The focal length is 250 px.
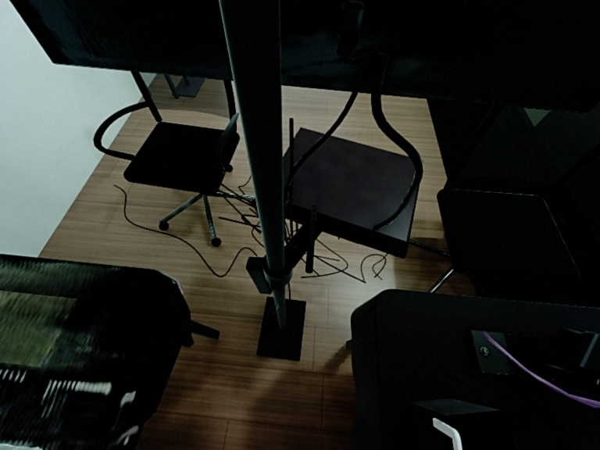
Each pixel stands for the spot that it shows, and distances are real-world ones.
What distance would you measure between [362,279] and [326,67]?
3.992 feet

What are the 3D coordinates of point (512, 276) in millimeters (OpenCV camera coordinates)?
(790, 193, 916)

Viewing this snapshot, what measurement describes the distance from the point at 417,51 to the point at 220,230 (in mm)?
1391

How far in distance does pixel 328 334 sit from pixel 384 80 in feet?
3.82

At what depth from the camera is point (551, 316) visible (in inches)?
20.87

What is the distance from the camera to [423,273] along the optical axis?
134.5 cm

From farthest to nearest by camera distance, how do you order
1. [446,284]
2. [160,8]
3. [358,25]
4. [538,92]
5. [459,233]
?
[446,284]
[459,233]
[538,92]
[160,8]
[358,25]

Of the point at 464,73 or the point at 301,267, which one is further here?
the point at 301,267

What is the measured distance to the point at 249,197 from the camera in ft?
4.87

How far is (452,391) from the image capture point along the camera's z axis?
18.24 inches

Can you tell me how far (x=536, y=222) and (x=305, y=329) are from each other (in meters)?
1.09

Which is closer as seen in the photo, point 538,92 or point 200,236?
point 538,92

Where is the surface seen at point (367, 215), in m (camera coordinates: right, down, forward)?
(0.138, -0.020, 0.503)

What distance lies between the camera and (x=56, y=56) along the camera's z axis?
267mm

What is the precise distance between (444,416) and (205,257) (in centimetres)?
127.6

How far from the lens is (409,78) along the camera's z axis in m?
0.24

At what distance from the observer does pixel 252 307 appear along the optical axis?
125.3 cm

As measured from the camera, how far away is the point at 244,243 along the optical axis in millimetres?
1427

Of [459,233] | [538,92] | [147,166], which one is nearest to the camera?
[538,92]

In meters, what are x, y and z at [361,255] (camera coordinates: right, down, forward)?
(0.348, 0.171, 1.397)

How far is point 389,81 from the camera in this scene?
0.814ft

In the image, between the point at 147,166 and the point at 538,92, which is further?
the point at 147,166

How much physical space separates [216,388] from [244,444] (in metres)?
0.23
